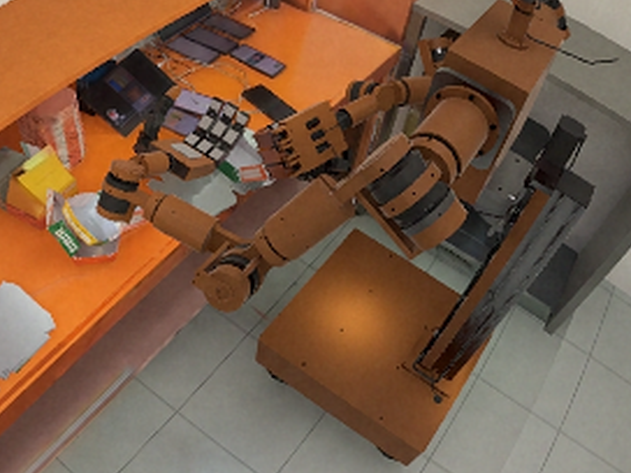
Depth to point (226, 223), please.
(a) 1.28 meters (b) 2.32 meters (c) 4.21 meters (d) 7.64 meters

b

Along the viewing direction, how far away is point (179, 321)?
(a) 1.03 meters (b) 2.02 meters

b

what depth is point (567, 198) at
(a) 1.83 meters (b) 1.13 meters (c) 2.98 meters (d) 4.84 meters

b

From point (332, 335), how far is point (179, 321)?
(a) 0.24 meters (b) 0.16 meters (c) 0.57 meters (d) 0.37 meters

c

